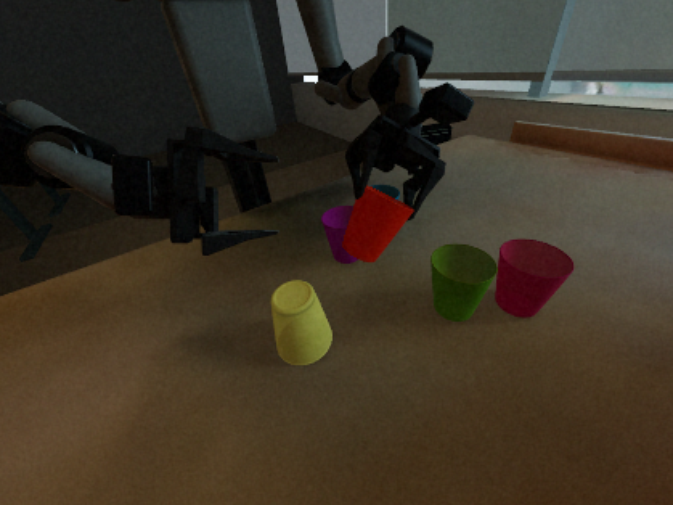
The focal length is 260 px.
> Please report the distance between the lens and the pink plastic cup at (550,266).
Approximately 347 mm
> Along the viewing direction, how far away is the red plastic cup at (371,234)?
Approximately 324 mm
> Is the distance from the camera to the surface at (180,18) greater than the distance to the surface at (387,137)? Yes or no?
Yes
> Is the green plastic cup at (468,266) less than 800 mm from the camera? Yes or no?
Yes
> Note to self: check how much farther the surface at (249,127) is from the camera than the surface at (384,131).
Approximately 305 mm
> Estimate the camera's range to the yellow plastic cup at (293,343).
Approximately 325 mm
